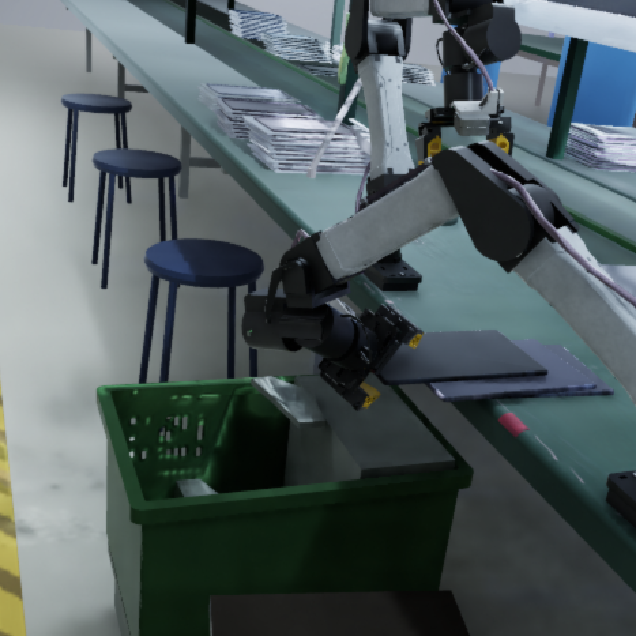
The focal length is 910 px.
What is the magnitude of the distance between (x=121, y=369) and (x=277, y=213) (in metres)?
1.015

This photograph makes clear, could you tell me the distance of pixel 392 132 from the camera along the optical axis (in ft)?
4.880

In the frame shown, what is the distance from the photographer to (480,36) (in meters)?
1.220

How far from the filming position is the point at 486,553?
6.713ft

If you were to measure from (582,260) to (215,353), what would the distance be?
2.171m

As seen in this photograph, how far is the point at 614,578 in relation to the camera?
2004 millimetres

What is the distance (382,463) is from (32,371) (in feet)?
4.986

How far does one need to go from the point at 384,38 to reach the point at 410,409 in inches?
25.42

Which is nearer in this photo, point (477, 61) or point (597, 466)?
point (597, 466)

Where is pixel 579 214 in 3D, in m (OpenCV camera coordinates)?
(0.611, -0.242, 2.123)

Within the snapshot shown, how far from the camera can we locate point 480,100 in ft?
4.246

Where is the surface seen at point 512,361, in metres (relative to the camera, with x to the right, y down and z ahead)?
(0.262, 0.058, 1.216)

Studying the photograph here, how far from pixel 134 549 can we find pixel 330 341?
58.0cm

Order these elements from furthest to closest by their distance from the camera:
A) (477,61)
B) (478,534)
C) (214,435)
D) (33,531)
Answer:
(478,534)
(33,531)
(214,435)
(477,61)

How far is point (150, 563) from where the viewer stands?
4.461 ft

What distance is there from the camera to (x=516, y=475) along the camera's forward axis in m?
2.388

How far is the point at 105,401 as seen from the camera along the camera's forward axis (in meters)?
1.591

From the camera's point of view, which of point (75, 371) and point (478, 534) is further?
point (75, 371)

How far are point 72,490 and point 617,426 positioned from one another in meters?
1.404

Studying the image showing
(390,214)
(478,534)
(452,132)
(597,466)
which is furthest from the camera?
(452,132)

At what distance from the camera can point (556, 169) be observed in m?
2.682

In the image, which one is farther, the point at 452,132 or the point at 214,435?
the point at 452,132

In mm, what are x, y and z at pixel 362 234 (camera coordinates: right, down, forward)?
(48, -88, 976)
